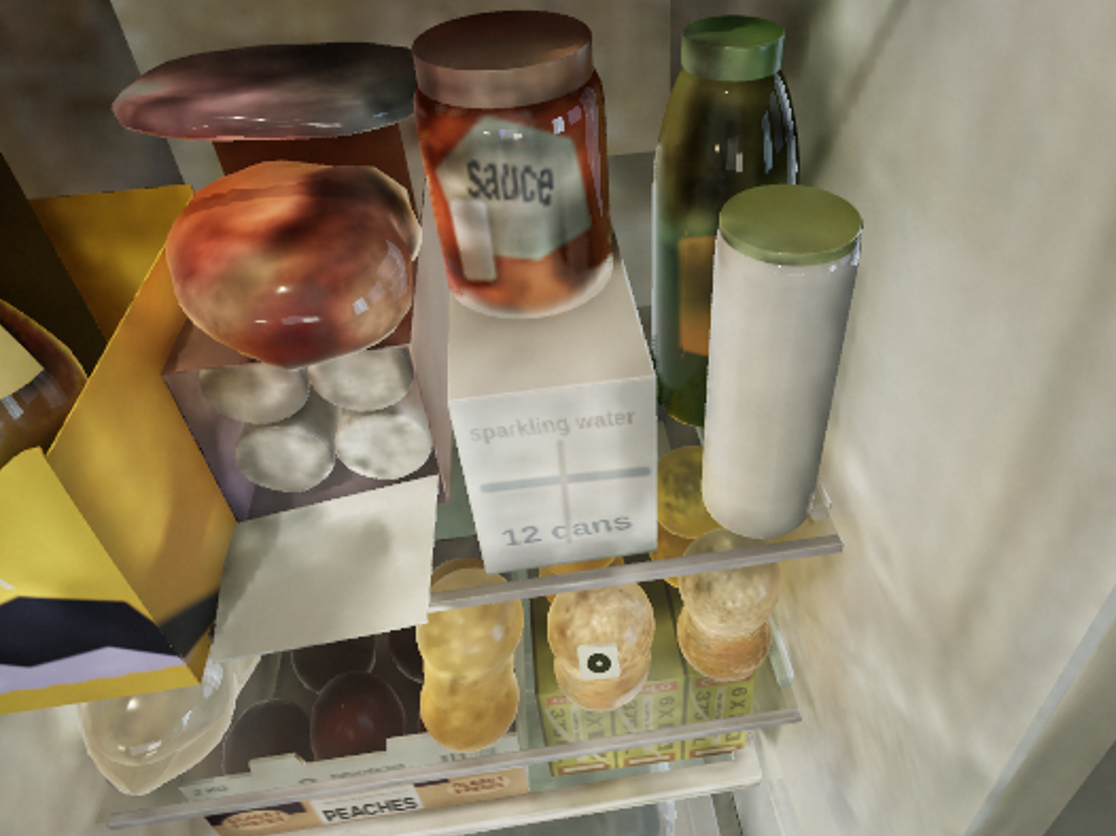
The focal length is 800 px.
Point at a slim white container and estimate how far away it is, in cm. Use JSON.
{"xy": [777, 247], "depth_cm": 28.8}
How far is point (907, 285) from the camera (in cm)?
30.2
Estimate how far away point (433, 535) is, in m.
0.390
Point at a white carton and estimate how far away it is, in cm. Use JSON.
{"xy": [539, 387], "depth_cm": 31.2}
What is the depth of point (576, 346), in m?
0.330
